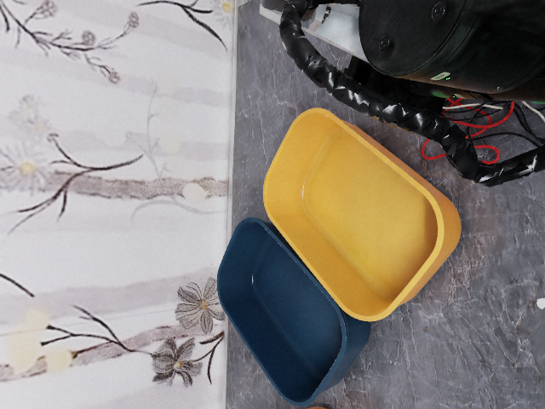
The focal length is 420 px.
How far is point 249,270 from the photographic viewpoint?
0.68 metres

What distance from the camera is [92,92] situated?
63.4cm

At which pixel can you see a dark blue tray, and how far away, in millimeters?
(266,271), 663 millimeters

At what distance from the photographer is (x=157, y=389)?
2.348 ft

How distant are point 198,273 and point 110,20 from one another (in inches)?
17.52

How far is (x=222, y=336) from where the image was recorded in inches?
31.08

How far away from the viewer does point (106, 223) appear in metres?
0.65

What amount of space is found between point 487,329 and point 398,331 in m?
0.10

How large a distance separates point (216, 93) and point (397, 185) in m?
0.41

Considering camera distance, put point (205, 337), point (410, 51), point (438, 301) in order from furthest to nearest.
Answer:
point (205, 337), point (438, 301), point (410, 51)

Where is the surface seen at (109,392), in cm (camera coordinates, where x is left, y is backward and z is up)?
(26.2, -66.3, -30.2)

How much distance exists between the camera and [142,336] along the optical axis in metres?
0.70

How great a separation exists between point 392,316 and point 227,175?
1.346 feet

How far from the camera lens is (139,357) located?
693 millimetres

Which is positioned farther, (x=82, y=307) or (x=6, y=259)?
(x=82, y=307)

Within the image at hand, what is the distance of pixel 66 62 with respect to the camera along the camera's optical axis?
2.000ft

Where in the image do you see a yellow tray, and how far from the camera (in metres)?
[321,163], 0.580 metres

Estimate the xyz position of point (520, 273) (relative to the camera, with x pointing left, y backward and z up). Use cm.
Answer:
(-23.0, -39.8, -6.4)

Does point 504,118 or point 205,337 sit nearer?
point 504,118
